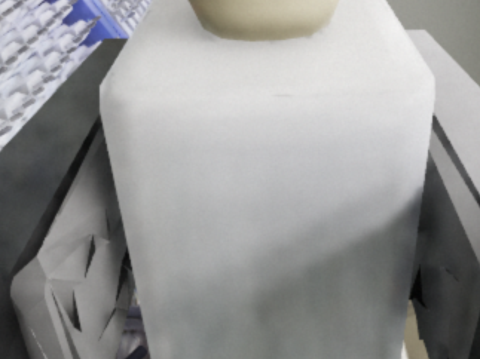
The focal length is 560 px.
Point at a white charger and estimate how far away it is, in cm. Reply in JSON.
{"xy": [219, 238], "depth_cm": 4.0}
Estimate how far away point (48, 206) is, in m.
0.038
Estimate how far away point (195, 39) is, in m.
0.045
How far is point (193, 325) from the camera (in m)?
0.045
